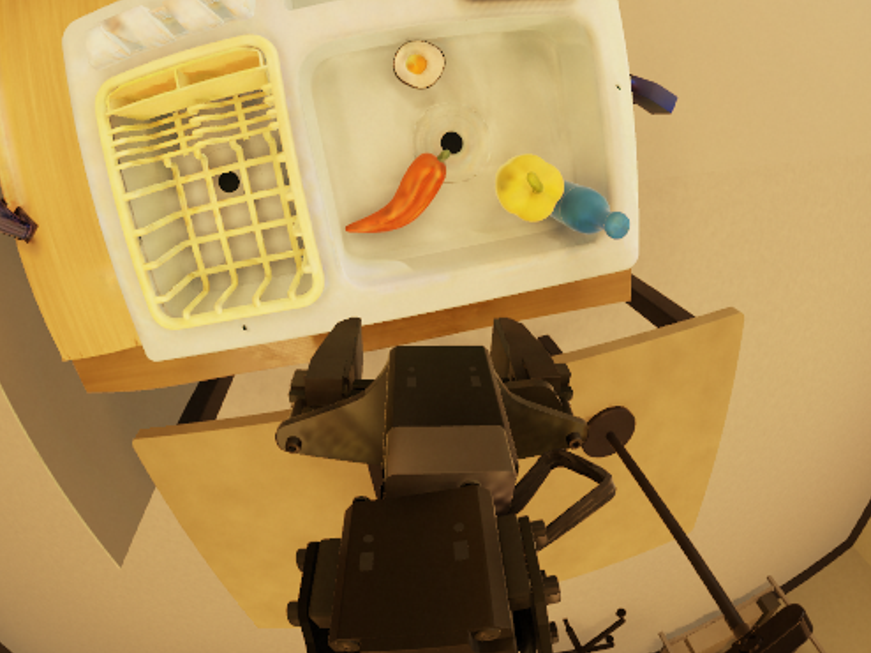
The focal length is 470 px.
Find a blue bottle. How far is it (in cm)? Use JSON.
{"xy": [577, 205], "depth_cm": 30.3}
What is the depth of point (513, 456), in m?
0.090
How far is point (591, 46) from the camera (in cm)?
27.9
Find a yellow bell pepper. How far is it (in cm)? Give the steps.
Location: (522, 186)
Opposite edges: (497, 169), (556, 202)
Apparent span = sqrt((556 - 497)**2 + (202 - 169)**2) = 68 px
True span ~ 4.6 cm
Depth = focal length * true span / apparent span = 470 * 4.6 / 68 = 31.8 cm
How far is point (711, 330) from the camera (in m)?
0.494
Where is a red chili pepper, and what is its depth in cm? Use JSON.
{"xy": [415, 195], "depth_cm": 33.3}
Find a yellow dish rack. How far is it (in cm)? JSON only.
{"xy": [191, 87], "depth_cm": 25.6}
